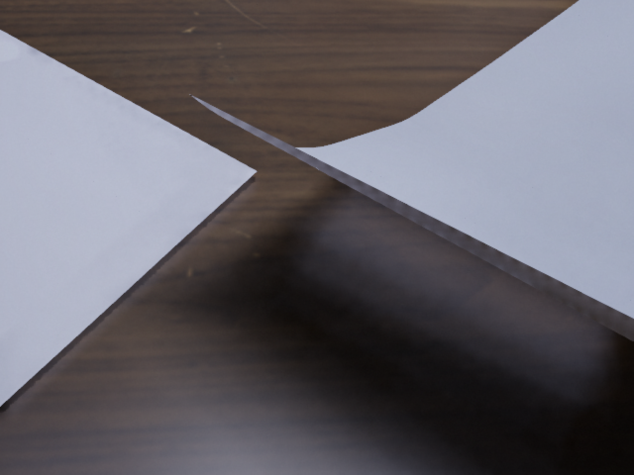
Which one's further back, the surface at column 440, row 458 or the surface at column 569, row 21?
Answer: The surface at column 569, row 21
What is the distance between the camera and the surface at column 607, row 119?
Answer: 11.9 inches
Between the surface at column 359, row 309 and the surface at column 569, row 21, what's the distance?
Answer: 7.1 inches
Q: distance between the surface at column 607, row 119 and the surface at column 440, row 458?
Answer: 6.3 inches
How far away from the viewer does the surface at column 62, row 146 sit?
Answer: 11.0 inches
So how far away from us is the surface at column 359, row 309 in this picture?
Answer: 9.6 inches
